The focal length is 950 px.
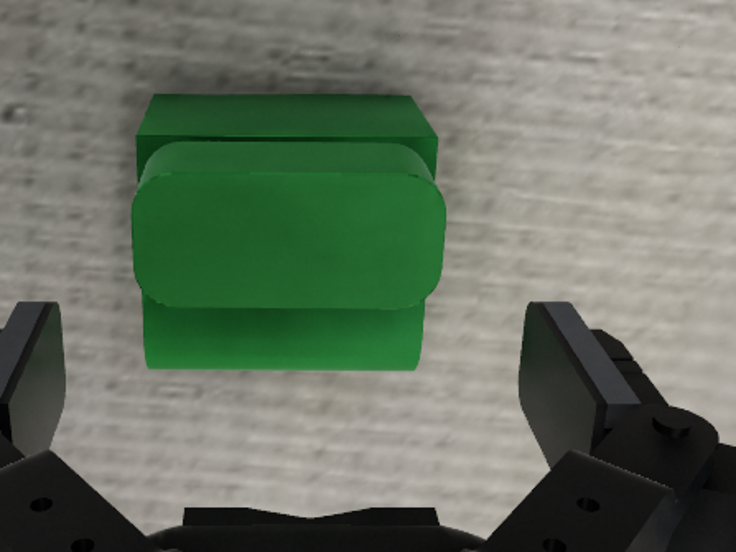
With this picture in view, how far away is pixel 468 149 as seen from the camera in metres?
0.238

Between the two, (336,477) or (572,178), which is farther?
(336,477)

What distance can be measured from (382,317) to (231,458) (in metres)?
0.082

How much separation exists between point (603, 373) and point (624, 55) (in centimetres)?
10.7

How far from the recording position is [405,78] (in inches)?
8.98

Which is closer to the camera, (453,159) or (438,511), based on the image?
(453,159)

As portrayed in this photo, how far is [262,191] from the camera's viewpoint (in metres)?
0.177

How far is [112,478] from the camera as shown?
0.883 ft

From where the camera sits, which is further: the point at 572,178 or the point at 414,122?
the point at 572,178

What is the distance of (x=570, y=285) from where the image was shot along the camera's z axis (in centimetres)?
25.8

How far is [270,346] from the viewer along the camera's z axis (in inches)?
8.42

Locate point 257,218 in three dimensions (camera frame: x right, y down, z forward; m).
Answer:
(-0.021, -0.011, 0.179)

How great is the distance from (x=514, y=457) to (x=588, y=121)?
0.098 meters

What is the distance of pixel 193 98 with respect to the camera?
0.722ft

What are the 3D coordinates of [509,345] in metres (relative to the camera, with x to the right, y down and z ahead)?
(0.037, 0.018, 0.263)

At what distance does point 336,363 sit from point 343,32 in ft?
0.254

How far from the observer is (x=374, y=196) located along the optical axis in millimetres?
180
